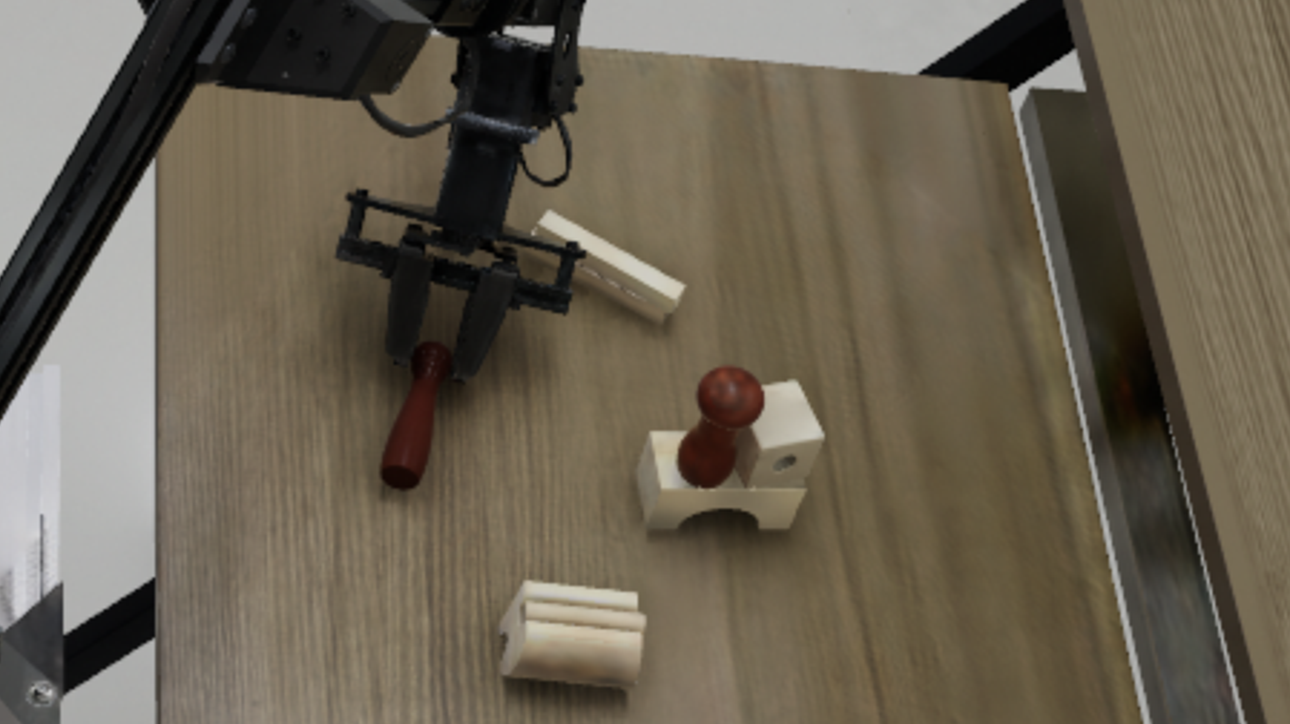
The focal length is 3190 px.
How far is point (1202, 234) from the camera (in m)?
1.299
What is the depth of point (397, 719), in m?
1.244
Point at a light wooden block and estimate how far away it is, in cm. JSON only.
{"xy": [662, 472], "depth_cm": 130.4}
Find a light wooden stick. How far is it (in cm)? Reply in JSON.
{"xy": [667, 288], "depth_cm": 137.7}
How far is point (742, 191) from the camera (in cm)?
144.8
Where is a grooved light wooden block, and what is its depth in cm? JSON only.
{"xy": [550, 662], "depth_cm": 124.6}
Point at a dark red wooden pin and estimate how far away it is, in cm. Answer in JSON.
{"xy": [699, 461], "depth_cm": 129.1}
